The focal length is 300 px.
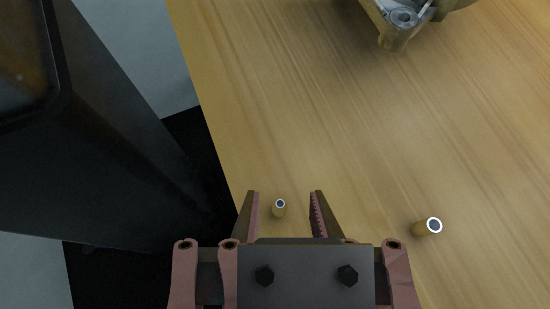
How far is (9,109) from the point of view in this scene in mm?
158

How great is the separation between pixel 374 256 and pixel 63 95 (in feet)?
0.60

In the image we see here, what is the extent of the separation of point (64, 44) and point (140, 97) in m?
0.17

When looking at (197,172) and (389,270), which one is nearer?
(389,270)

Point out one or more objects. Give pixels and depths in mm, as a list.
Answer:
- small socket [432,223]: 221 mm

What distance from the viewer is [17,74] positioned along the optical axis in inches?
5.81

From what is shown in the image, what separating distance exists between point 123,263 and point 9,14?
25.38 inches

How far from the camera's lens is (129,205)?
0.31 metres

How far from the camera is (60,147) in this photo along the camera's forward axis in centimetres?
18.9

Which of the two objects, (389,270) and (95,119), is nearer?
(389,270)

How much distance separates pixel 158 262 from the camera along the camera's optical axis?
0.68 meters

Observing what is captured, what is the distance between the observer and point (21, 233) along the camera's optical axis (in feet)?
0.89

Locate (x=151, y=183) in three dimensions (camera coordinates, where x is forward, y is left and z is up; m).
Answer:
(0.292, 0.120, -0.028)

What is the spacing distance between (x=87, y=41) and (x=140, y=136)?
0.09m

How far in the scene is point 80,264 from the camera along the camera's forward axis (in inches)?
26.62

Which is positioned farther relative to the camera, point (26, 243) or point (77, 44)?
point (26, 243)

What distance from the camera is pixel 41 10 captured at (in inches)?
7.68

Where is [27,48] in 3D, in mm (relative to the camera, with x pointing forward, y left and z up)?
(158, 130, 56)
